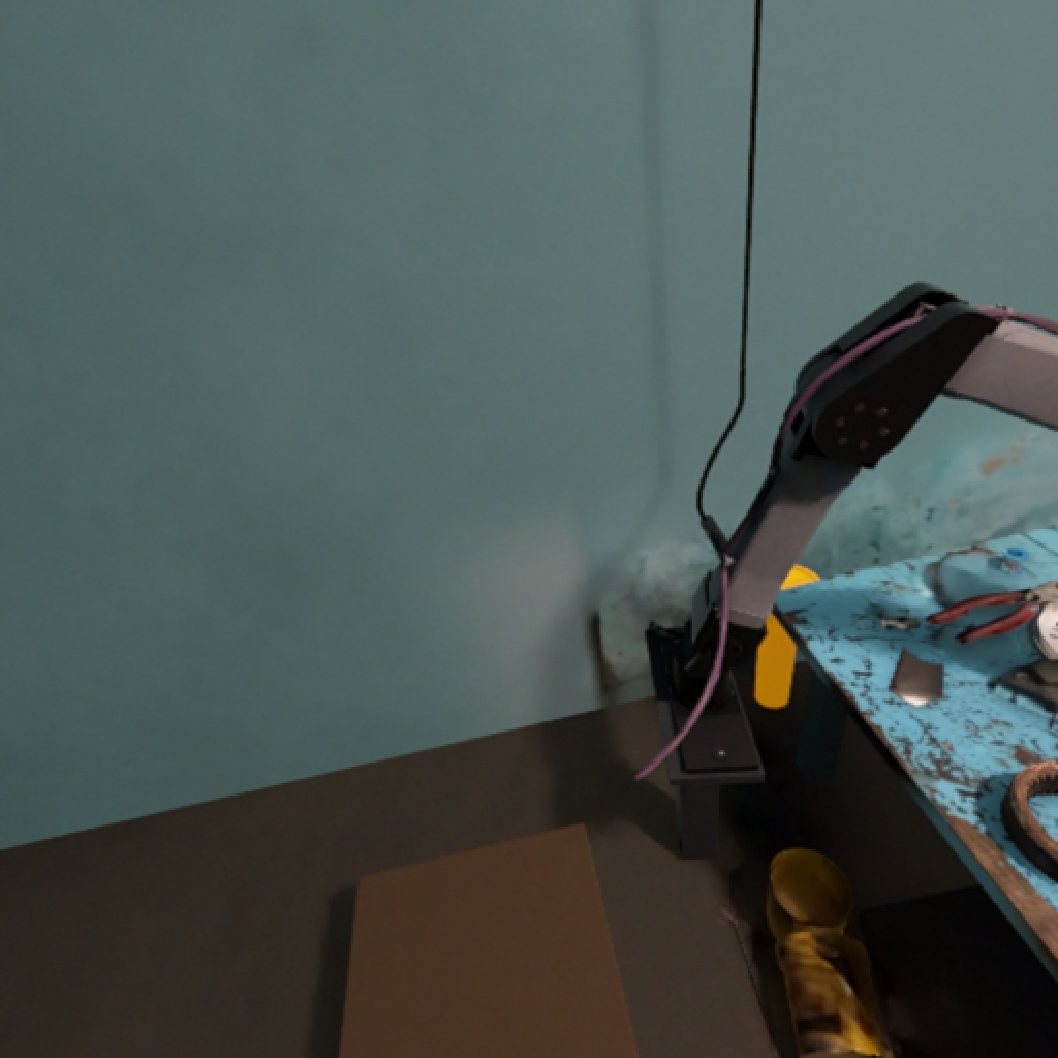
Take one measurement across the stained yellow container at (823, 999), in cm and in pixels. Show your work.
True size ≈ 9.7 cm
Edges: (789, 1008), (873, 988)
Size in pixels = √((873 − 789)² + (1008 − 988)²) = 86 px
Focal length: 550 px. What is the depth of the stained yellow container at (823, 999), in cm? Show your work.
Depth = focal length × true size / size in pixels = 550 × 9.7 / 86 = 62.0 cm
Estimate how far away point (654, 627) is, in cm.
74.7
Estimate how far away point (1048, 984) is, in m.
0.640
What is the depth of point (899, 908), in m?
0.723
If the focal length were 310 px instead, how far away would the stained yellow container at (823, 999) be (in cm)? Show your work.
Depth = focal length × true size / size in pixels = 310 × 9.7 / 86 = 35.0 cm
